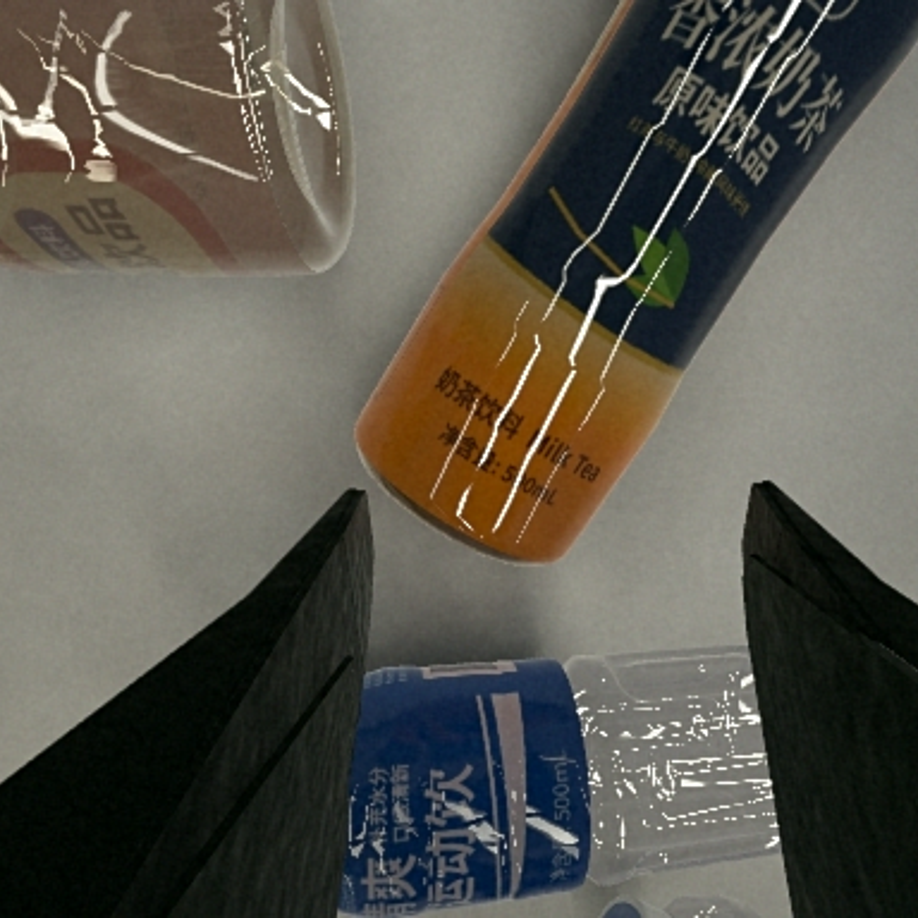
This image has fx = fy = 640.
Question: Which of the point at (17, 637) or the orange plastic bottle located at (787, 82) is nearest the gripper's fingertips?
A: the point at (17, 637) B: the orange plastic bottle located at (787, 82)
Answer: B

Question: Where along the depth axis is the point at (849, 460), counting from the camera?
A: 6 inches B: 9 inches
Answer: B

Question: What is the forward (approach-axis) distance from the jaw tips to the point at (775, 407)?
A: 13 inches B: 8 inches C: 5 inches
Answer: C

Question: How far should the hand move laterally to line up with the point at (849, 460)?
A: right 4 inches B: left 4 inches
Answer: A

Question: In this wrist-cam shot, is the point at (775, 407) on the left or the right side of the fingers?
A: left B: right
Answer: B

